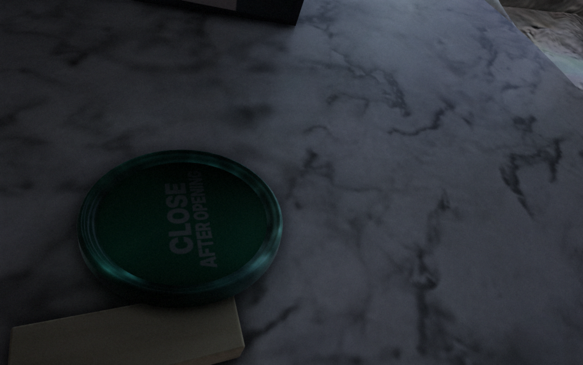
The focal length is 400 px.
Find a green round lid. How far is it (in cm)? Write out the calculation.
Location: (183, 219)
Edges: (76, 228), (282, 228)
Apparent span = 282 - 76 = 206 px
Actual span ~ 8.4 cm
Depth = focal length * actual span / apparent span = 400 * 8.4 / 206 = 16.3 cm
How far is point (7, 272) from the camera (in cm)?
15.6
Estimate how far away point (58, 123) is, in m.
0.204
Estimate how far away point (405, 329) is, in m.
0.183
